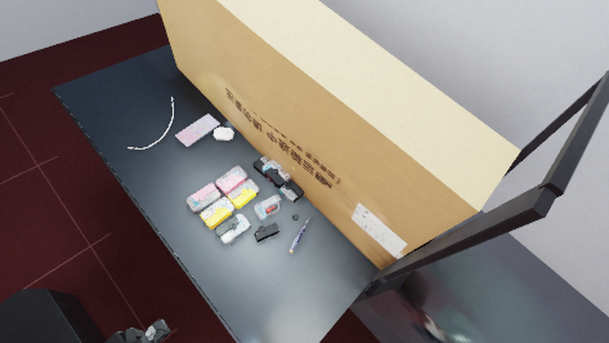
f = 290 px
closest to cam between the large brown cardboard box at <274, 90> and the yellow grey block at <228, 208>? Reply in plain English. Should be the large brown cardboard box.
closest to cam between the pink grey block at <202, 195> and pixel <236, 48>? Reply in plain English. Should be pixel <236, 48>.
closest to cam between pixel <52, 311> and pixel <357, 151>? Reply in plain English. Should be pixel <357, 151>.
closest to cam between pixel <368, 246> and pixel <71, 317>? Reply in plain English. Should be pixel <368, 246>.
closest to cam between pixel <233, 182> and pixel <439, 212>? Reply in plain English. Should be pixel <439, 212>.
Not the pixel distance, the real one: how far is pixel <52, 311> from pixel <236, 48>? Use mm. Reply in plain English. Somewhere around 1222 millimeters.
How far are the yellow grey block at <228, 208> and the pink grey block at <202, 195> from each other? Use mm. Reply in plain English. It's about 89 millimeters.
